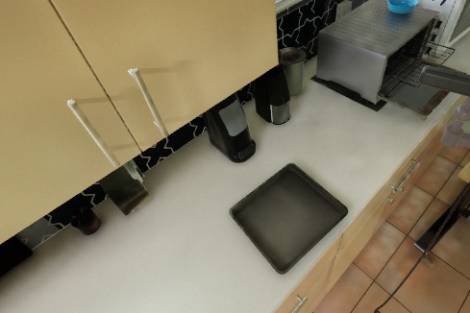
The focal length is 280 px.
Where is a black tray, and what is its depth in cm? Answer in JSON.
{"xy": [279, 214], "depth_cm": 88.2}
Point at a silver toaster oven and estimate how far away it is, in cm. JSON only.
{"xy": [360, 43], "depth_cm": 105.4}
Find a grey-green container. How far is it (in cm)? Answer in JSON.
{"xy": [294, 58], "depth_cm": 117.5}
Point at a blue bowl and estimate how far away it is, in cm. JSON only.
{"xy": [400, 4], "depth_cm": 122.3}
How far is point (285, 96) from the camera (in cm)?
108.3
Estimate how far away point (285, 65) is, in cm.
116.0
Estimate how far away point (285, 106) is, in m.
1.11
